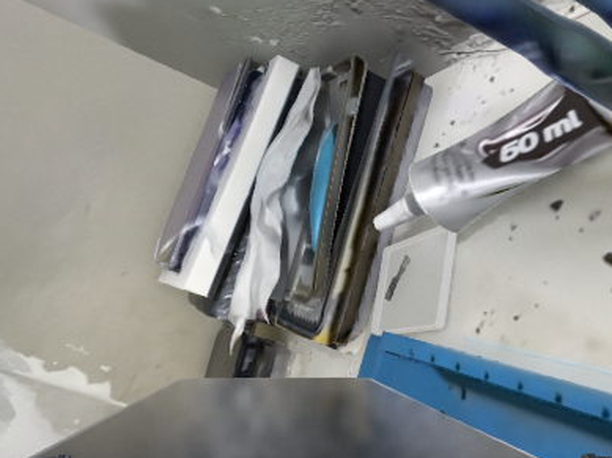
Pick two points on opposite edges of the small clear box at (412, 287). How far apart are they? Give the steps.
True span ≈ 4.8 cm
Opposite edges: (407, 333), (420, 233)
Span in the image = √((420 - 407)² + (333 - 233)²) = 101 px
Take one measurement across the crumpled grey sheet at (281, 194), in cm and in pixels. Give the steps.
True span ≈ 14.5 cm
Opposite edges: (247, 319), (316, 67)
Span in the image = √((316 - 247)² + (319 - 67)²) = 261 px
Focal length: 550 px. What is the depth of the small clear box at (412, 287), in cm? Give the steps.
Depth = focal length · true span / span in the image = 550 · 4.8 / 101 = 26.1 cm
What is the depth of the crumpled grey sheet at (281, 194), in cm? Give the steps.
Depth = focal length · true span / span in the image = 550 · 14.5 / 261 = 30.6 cm
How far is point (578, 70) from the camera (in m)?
0.096
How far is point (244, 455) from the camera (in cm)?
8.3
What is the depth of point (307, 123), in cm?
28.3
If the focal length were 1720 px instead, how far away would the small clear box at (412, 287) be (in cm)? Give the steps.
Depth = focal length · true span / span in the image = 1720 · 4.8 / 101 = 81.7 cm
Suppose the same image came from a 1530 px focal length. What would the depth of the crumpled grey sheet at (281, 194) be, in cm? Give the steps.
Depth = focal length · true span / span in the image = 1530 · 14.5 / 261 = 85.0 cm
